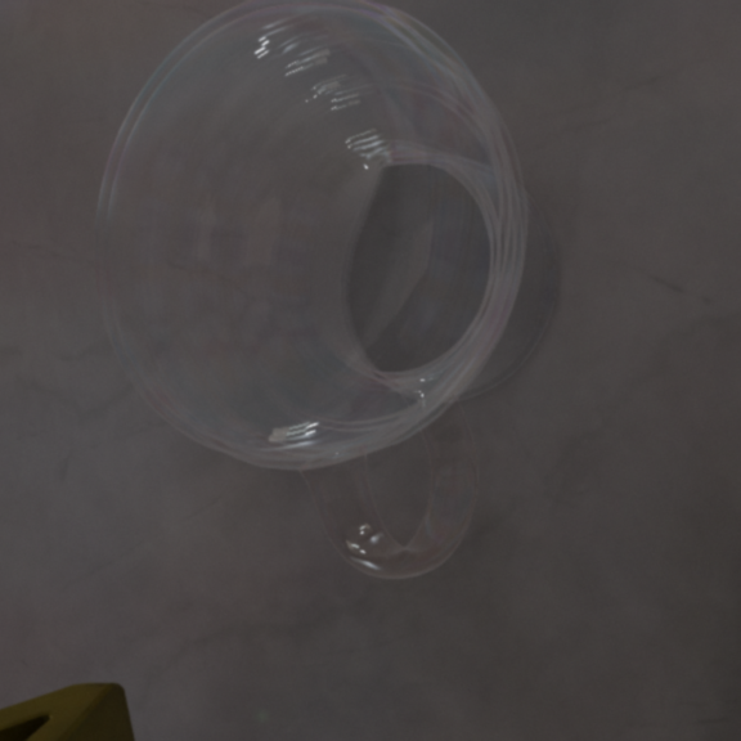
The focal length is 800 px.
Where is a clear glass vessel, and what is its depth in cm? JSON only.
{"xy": [318, 165], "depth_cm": 15.9}
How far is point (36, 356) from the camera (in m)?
0.356
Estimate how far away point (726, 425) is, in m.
0.209
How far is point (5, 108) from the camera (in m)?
0.378
